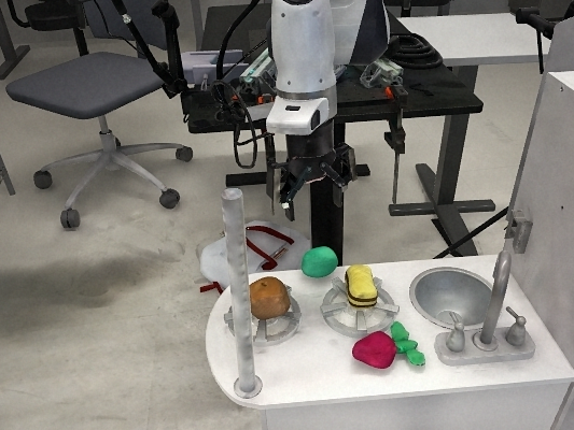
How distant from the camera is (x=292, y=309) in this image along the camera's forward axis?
3.031 feet

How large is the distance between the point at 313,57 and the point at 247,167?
17.9 centimetres

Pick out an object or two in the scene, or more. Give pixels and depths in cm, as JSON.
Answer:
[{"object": "green round plushy", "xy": [327, 262], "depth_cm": 96.2}, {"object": "pink plushy", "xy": [376, 344], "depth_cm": 80.5}, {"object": "office chair", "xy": [113, 89], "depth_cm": 178.7}, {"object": "tap knob", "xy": [512, 337], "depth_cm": 82.0}, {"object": "tap spout", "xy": [499, 273], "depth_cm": 76.4}, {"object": "yellow plushy", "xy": [359, 284], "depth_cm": 88.3}]

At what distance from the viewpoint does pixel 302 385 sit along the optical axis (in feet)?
2.619

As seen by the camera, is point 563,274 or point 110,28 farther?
point 110,28

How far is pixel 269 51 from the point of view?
29.89 inches

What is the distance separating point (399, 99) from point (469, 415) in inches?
22.68

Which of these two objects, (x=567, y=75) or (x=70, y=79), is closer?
(x=567, y=75)

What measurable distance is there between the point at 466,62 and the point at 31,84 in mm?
1491

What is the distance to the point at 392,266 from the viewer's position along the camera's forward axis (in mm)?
1020

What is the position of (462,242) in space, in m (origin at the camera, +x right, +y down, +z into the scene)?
(0.505, 0.079, 1.466)

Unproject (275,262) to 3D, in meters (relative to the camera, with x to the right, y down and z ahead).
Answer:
(-0.038, 0.152, 1.625)

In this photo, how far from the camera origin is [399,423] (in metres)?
0.840

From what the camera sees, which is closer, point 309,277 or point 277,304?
point 277,304

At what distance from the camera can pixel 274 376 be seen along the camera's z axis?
81.4 cm

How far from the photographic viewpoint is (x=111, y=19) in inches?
80.40

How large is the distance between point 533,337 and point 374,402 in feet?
0.976

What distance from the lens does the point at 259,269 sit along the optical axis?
160.7cm
